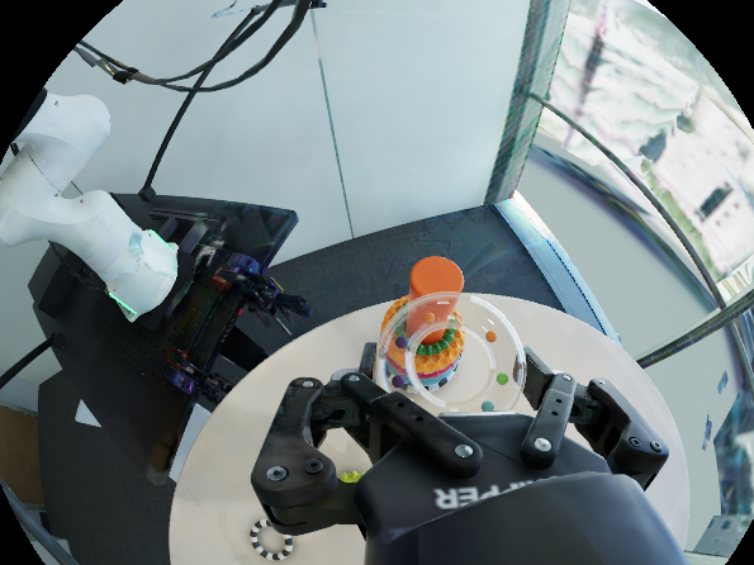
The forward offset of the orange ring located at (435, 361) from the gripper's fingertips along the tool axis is 8.9 centimetres.
